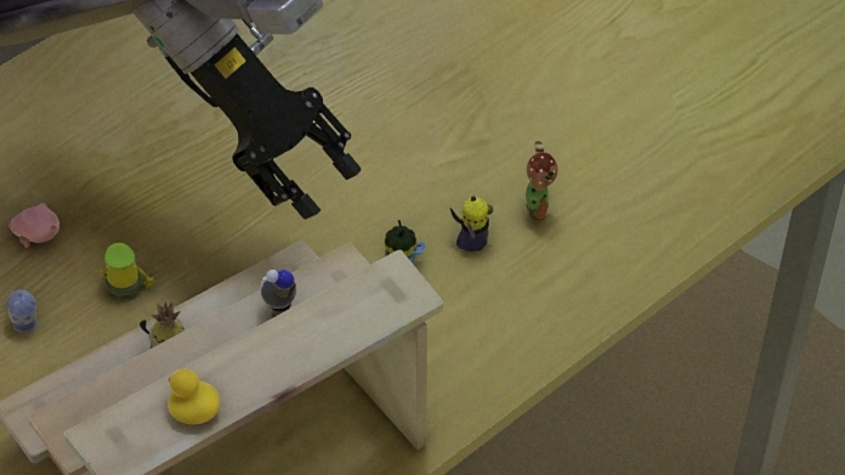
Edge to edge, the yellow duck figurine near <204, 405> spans 0.1ft.
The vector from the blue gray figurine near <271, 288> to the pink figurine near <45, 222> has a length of 0.9ft.
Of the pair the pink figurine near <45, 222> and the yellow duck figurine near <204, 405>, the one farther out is the pink figurine.
